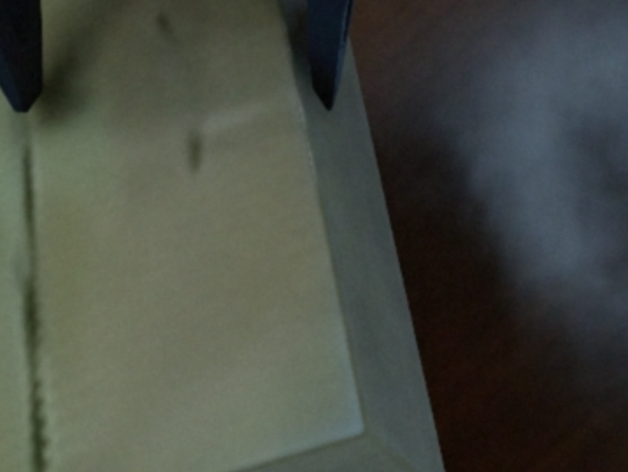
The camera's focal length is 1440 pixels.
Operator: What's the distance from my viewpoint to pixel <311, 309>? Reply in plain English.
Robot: Pixel <311, 309> sits about 29.8 cm away.
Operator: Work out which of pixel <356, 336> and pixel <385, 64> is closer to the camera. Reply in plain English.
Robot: It's pixel <356, 336>.
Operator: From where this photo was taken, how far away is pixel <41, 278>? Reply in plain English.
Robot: 33.7 cm from the camera.
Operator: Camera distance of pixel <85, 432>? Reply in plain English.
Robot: About 31.2 cm.
